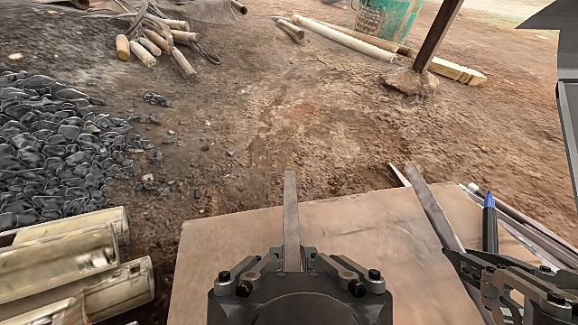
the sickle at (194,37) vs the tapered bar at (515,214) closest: the tapered bar
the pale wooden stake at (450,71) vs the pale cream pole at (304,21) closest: the pale wooden stake
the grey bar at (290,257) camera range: 20.3 cm
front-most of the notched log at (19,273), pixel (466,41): the notched log at (19,273)
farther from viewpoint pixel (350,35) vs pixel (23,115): pixel (350,35)
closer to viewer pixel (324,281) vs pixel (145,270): pixel (324,281)
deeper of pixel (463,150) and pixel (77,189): pixel (463,150)
